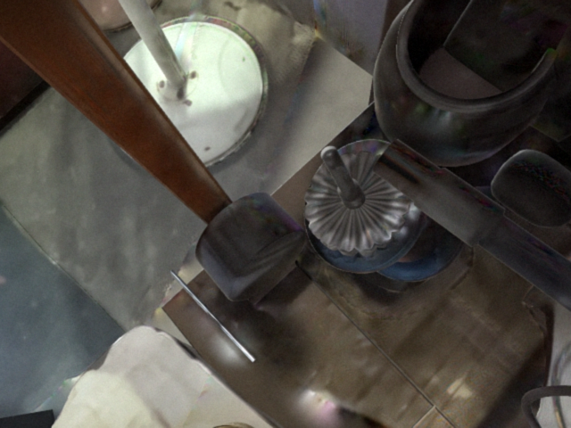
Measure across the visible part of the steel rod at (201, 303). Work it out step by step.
Physical size ≈ 18.5 cm
Edges: (171, 271), (254, 360)
Size in the image = √((254 − 171)² + (360 − 271)²) = 122 px
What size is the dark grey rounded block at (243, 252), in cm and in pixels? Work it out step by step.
Physical size ≈ 12.7 cm
Edges: (213, 280), (287, 212)
Size in the image = √((287 − 213)² + (280 − 212)²) = 100 px
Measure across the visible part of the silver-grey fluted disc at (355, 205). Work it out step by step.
Physical size ≈ 11.7 cm
Edges: (338, 249), (375, 156)
Size in the image = √((375 − 338)² + (249 − 156)²) = 100 px
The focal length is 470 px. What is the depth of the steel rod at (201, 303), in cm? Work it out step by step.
Depth = focal length × physical size ÷ size in the image = 470 × 18.5 ÷ 122 = 71.3 cm
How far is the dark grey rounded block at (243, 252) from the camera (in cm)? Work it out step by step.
Depth = focal length × physical size ÷ size in the image = 470 × 12.7 ÷ 100 = 59.7 cm
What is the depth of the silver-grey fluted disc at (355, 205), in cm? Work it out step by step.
Depth = focal length × physical size ÷ size in the image = 470 × 11.7 ÷ 100 = 55.0 cm
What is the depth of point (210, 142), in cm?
103.9
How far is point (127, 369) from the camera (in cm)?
64.2
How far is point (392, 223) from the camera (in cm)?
50.5
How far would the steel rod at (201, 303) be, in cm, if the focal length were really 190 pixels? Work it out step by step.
Depth = focal length × physical size ÷ size in the image = 190 × 18.5 ÷ 122 = 28.8 cm
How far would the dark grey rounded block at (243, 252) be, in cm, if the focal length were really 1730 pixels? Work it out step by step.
Depth = focal length × physical size ÷ size in the image = 1730 × 12.7 ÷ 100 = 219.7 cm
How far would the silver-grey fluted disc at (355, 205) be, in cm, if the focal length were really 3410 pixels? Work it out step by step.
Depth = focal length × physical size ÷ size in the image = 3410 × 11.7 ÷ 100 = 399.0 cm
